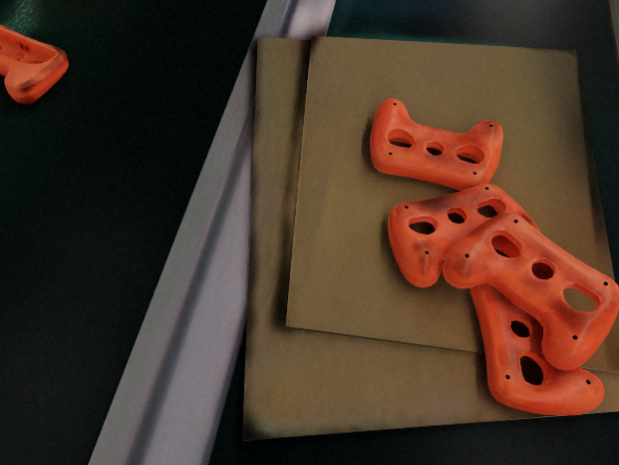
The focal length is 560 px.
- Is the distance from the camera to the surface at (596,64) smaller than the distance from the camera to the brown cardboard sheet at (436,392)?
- Nope.
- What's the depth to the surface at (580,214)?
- Around 58.9 centimeters.
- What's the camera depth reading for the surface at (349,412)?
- Around 46.8 centimeters.
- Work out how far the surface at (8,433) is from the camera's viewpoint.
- Around 46.0 centimeters.
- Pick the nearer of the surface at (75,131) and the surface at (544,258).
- The surface at (544,258).
